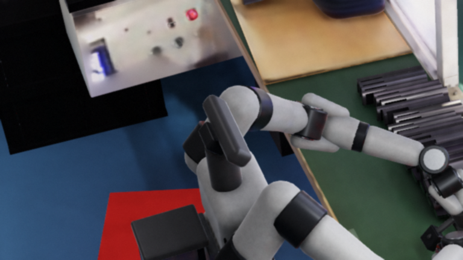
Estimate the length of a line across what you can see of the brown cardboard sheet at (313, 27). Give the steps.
Actual size ≈ 37.8 cm
Endpoints: (247, 42), (384, 12)
Apparent size = sqrt((384 - 247)^2 + (42 - 12)^2) = 140 px
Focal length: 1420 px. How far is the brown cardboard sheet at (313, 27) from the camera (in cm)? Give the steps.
Distance from the camera = focal length * actual size / apparent size = 1420 * 37.8 / 140 = 383.4 cm
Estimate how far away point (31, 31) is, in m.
4.53
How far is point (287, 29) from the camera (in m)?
3.79
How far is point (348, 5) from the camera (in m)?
3.74
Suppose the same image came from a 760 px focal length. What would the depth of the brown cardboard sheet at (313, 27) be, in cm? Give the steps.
Distance from the camera = focal length * actual size / apparent size = 760 * 37.8 / 140 = 205.2 cm
